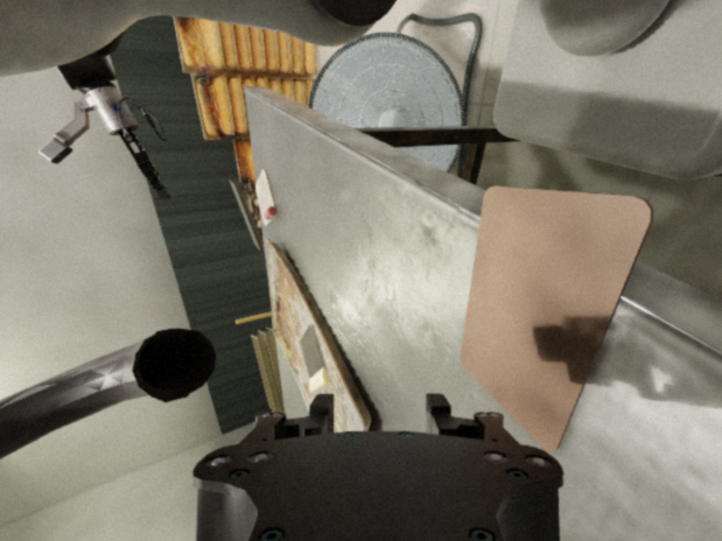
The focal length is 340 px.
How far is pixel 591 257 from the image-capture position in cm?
14.7

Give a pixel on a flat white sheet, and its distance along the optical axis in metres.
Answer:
[263,178], 0.726 metres

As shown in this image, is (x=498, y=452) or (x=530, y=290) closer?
(x=498, y=452)

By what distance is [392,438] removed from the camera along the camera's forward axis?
9.5cm

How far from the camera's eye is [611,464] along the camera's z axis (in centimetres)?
16.1

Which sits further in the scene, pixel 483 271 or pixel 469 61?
pixel 469 61

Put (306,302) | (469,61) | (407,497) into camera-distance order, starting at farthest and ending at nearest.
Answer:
(469,61) > (306,302) > (407,497)

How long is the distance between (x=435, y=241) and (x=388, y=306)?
11.2cm

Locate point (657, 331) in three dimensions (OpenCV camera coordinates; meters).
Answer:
(0.125, 0.026, 0.132)

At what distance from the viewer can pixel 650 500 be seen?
0.483 feet

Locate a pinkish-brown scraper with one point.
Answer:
[520,288]

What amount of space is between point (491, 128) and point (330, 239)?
70.6 centimetres

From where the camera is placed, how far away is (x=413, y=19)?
1.338m

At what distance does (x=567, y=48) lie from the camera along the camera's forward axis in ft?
1.776

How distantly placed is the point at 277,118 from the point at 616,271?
0.538 m

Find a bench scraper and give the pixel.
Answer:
(308, 342)

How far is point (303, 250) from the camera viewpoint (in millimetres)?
581

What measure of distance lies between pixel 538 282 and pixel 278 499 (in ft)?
0.529

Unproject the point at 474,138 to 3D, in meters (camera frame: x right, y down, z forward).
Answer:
(0.314, -0.360, 0.900)

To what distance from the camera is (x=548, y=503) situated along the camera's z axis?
71 millimetres
